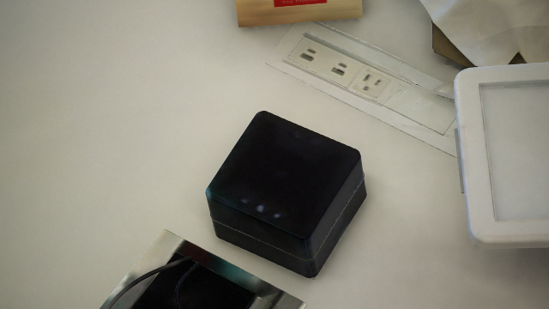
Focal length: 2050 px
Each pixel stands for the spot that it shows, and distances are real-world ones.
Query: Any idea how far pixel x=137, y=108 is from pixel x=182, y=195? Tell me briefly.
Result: About 0.4ft, straight-line.
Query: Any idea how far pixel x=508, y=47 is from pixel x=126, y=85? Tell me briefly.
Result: About 1.3ft, straight-line.
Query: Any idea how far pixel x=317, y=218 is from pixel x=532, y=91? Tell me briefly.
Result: About 0.8ft, straight-line.
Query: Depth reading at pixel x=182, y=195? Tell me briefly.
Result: 6.7ft.
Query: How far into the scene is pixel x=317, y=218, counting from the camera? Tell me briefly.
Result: Depth: 6.3ft.
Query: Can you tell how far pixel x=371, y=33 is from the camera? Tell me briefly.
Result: 7.0ft from the camera.
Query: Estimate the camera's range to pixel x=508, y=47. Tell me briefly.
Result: Close to 6.8ft.
